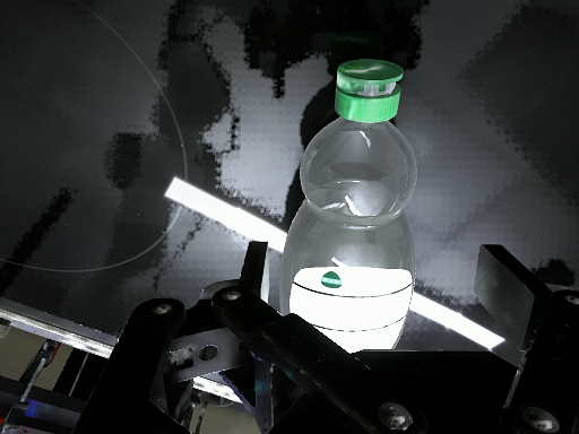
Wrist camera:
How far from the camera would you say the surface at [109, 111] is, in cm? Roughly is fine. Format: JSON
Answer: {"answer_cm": 23}
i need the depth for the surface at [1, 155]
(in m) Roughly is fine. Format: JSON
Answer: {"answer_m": 0.25}
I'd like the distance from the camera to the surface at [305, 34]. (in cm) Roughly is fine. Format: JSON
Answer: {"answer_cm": 20}
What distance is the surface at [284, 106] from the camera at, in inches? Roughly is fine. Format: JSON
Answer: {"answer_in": 9}
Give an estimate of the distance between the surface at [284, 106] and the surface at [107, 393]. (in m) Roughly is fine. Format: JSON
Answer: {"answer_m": 0.18}
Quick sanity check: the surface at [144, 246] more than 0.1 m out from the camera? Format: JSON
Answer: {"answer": true}
